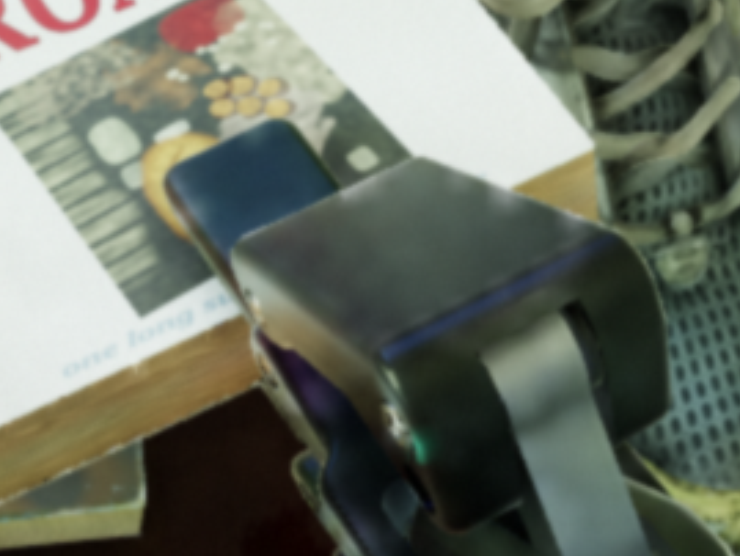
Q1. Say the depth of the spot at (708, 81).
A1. Roughly 33.9 centimetres.

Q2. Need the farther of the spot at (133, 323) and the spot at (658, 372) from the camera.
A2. The spot at (133, 323).

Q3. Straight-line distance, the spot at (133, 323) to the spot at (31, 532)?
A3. Roughly 14.7 centimetres.

